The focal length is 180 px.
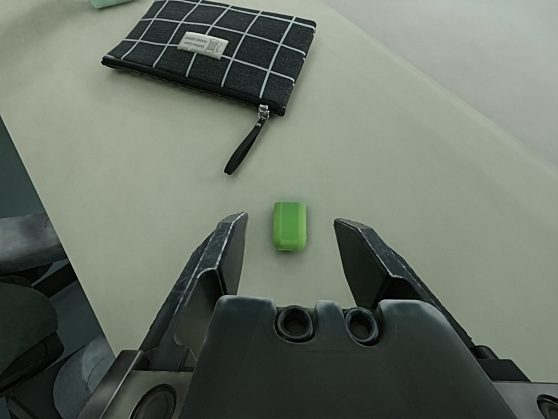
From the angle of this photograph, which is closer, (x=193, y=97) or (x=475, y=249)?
(x=475, y=249)

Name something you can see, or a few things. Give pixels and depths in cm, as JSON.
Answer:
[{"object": "black grid pouch", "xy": [236, 62], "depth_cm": 18.5}]

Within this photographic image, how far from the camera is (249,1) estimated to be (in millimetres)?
245

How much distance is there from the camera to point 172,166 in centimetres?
17.4

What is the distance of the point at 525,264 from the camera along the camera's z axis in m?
0.146

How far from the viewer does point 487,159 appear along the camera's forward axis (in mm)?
173

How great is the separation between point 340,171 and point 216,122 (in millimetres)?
137

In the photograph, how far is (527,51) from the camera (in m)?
0.213

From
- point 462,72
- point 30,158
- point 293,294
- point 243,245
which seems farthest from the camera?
point 462,72

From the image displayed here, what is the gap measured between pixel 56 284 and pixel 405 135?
132.0 centimetres

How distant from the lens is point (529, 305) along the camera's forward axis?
0.137 m

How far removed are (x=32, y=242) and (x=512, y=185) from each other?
585 millimetres

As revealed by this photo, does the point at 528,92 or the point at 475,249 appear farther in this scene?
the point at 528,92

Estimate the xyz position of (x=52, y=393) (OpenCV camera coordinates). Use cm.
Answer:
(-27.9, 22.6, 22.1)

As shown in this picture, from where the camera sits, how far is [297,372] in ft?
0.067

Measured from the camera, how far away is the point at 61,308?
0.848 meters

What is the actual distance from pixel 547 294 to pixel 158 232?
12.48 inches

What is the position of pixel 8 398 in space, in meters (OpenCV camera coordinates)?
(-1.016, 0.708, 0.673)
